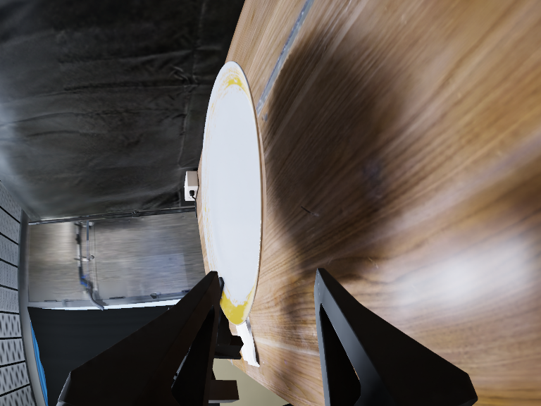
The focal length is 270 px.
the white plate near (232, 168) camera distance (cm) = 27.2
the spot at pixel (385, 65) camera distance (cm) = 17.5
the white power socket box near (191, 180) camera distance (cm) = 104.2
the spot at pixel (511, 201) camera distance (cm) = 10.2
the spot at pixel (301, 304) camera distance (cm) = 32.6
